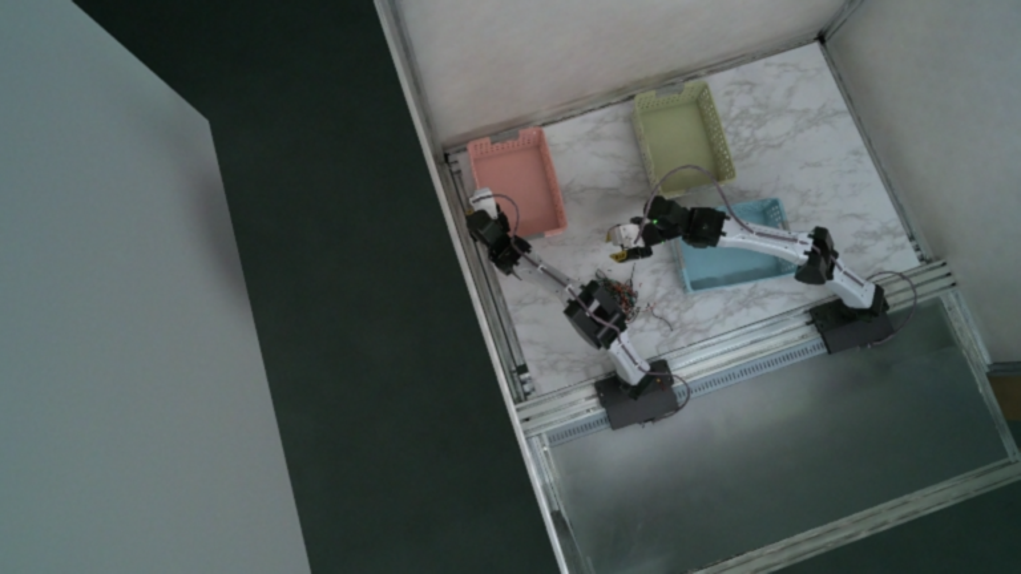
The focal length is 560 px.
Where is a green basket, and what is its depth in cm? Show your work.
Pixel: (670, 148)
Endpoints: (641, 151), (722, 128)
Span in pixels = √((722 − 641)² + (151 − 128)²) = 84 px
True span ≈ 22.2 cm
Depth = focal length × true span / span in pixels = 560 × 22.2 / 84 = 148.0 cm
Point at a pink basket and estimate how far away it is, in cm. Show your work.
Pixel: (529, 188)
Endpoints: (503, 133), (530, 240)
Span in pixels = √((530 − 503)² + (240 − 133)²) = 110 px
True span ≈ 30.3 cm
Depth = focal length × true span / span in pixels = 560 × 30.3 / 110 = 154.3 cm
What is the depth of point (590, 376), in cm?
147.2
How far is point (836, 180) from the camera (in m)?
1.567
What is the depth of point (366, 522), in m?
2.155
